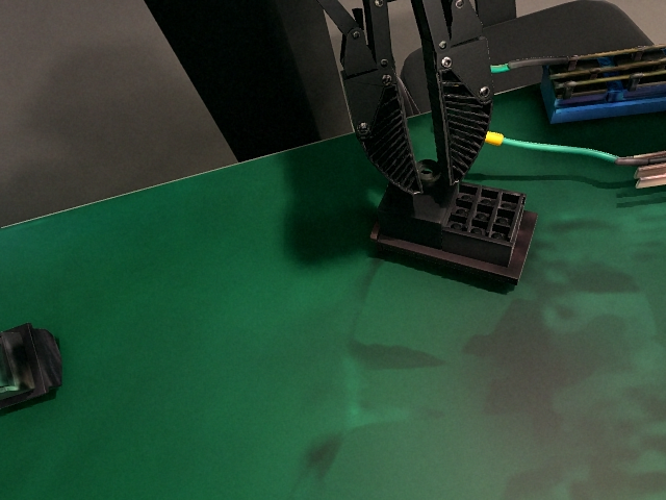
What's the z-distance of the black connector block seen at 490,239 from the camera? Use centimetres. Format: JSON
=> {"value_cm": 25.8}
Pick the nearer of the spot at 14,253 and the spot at 235,94. Format: JSON
=> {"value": "spot at 14,253"}
Which is the closer of the two, the spot at 328,467 or the spot at 367,240? Format: JSON
=> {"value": "spot at 328,467"}
Next, the distance between the black connector block seen at 490,239 and the spot at 123,365. Use centimetres. Format: JSON
=> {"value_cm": 26.2}
Distance of the spot at 328,467 relative to the spot at 5,402? Use centimetres. Format: JSON
=> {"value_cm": 22.6}
Could you estimate how far the spot at 5,402 is from the camera? Use centimetres. Format: JSON
=> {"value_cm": 30.9}
What's the straight distance from the spot at 235,94 over to the spot at 367,240? Use centimetres. Format: JSON
=> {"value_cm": 34.9}
